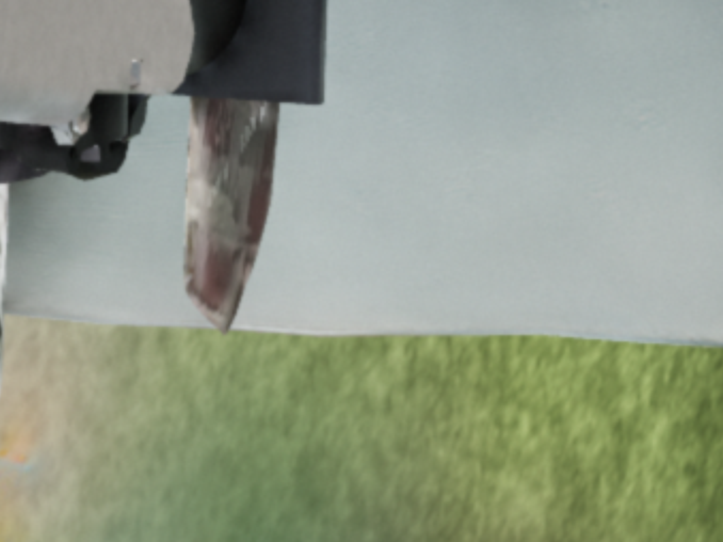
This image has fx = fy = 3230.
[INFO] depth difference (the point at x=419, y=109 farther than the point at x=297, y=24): 0.33m
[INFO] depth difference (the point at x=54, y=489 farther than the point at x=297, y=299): 1.17m
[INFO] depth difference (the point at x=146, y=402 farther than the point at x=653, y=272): 1.37m
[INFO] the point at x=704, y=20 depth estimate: 1.20m
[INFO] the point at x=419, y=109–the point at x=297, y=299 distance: 0.10m
